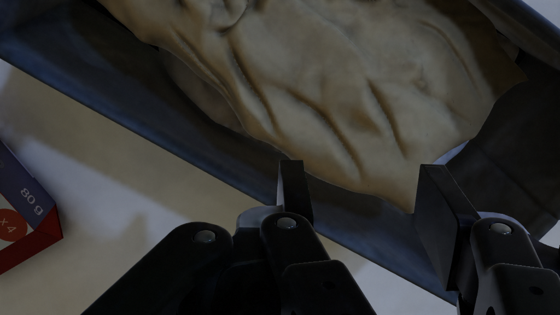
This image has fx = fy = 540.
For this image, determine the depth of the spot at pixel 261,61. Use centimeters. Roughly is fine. Relative to the camera, the spot at pixel 261,61 sits at a depth of 23cm.
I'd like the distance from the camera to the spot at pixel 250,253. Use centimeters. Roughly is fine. The distance from the camera to the spot at pixel 250,253 is 12cm.
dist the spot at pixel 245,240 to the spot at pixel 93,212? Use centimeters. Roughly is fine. The spot at pixel 245,240 and the spot at pixel 93,212 sit about 32cm from each other.
